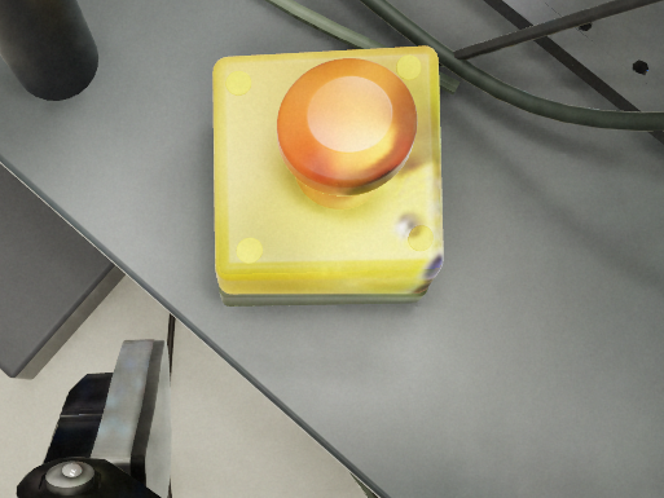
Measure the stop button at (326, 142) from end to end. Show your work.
Physical span ≈ 8.4 cm
Opposite edges: (325, 51), (330, 305)
Span in the image = √((330 - 325)² + (305 - 51)²) = 254 px
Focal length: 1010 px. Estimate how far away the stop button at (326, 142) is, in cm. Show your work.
Distance from the camera = focal length · physical span / span in the image = 1010 · 8.4 / 254 = 33.4 cm
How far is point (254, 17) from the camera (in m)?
0.378
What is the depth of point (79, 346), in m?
1.111
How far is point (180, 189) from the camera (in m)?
0.367
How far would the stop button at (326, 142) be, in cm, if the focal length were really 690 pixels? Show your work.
Distance from the camera = focal length · physical span / span in the image = 690 · 8.4 / 254 = 22.8 cm
